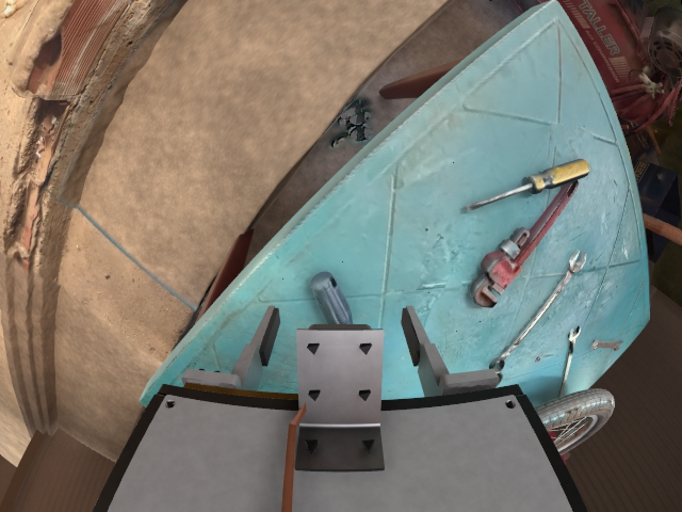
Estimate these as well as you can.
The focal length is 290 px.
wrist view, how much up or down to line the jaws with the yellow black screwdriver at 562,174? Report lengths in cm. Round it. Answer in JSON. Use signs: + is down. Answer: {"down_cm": -10}
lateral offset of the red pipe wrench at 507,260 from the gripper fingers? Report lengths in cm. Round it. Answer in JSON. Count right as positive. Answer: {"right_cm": 17}
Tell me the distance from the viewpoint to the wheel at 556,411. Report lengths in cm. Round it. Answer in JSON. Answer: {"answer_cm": 32}
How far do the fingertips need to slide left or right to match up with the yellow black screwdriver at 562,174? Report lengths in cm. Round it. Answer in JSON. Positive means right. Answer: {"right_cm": 22}
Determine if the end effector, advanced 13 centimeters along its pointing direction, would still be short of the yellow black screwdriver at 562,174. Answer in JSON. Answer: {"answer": false}
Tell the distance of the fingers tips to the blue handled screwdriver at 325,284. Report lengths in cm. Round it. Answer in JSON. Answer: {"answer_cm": 6}
